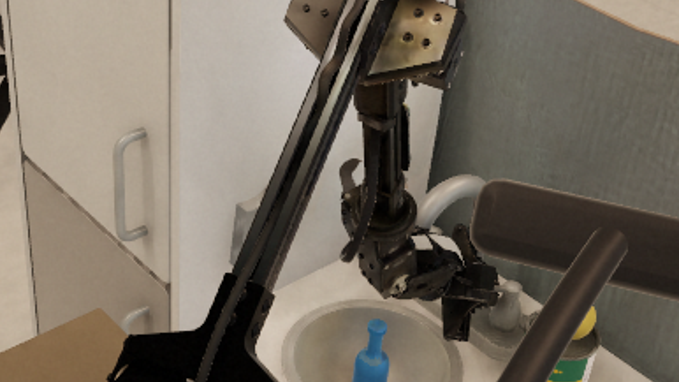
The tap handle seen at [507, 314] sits 103.2cm from the camera.
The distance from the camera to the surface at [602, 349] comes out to 105.9cm.
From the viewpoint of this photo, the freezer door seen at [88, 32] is 95.0cm away.
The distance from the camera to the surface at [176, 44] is 85.1cm.
